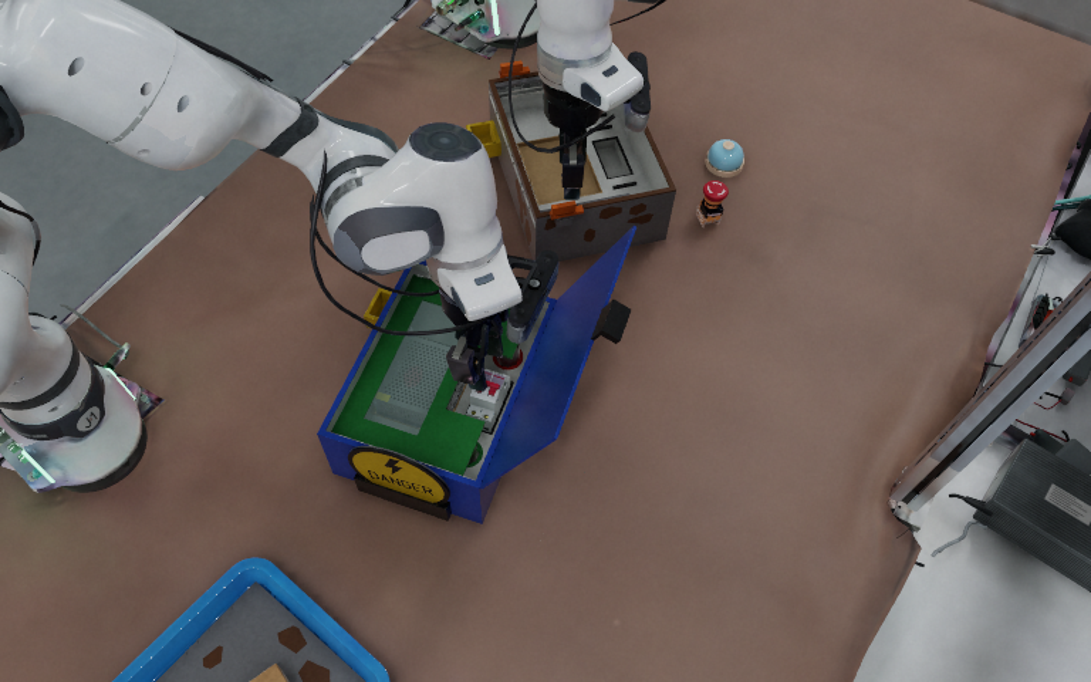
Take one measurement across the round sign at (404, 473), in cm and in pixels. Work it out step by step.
True size ≈ 13.8 cm
Opposite edges: (348, 454), (450, 489)
Size in pixels = √((450 - 348)² + (489 - 454)²) = 108 px
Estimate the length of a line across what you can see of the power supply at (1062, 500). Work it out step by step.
True size ≈ 13.3 cm
Opposite edges: (1029, 554), (1082, 470)
Size in pixels = √((1082 - 1029)² + (554 - 470)²) = 99 px
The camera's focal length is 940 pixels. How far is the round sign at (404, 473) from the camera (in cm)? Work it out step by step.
Depth = focal length × true size / size in pixels = 940 × 13.8 / 108 = 120.1 cm
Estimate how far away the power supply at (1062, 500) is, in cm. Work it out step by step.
Depth = focal length × true size / size in pixels = 940 × 13.3 / 99 = 126.3 cm
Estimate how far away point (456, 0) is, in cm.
169.1
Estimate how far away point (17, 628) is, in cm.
116.5
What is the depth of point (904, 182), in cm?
160.0
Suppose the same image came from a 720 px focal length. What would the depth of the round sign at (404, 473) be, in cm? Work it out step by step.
Depth = focal length × true size / size in pixels = 720 × 13.8 / 108 = 92.0 cm
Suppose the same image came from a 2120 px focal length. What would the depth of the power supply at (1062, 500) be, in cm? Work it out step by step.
Depth = focal length × true size / size in pixels = 2120 × 13.3 / 99 = 284.8 cm
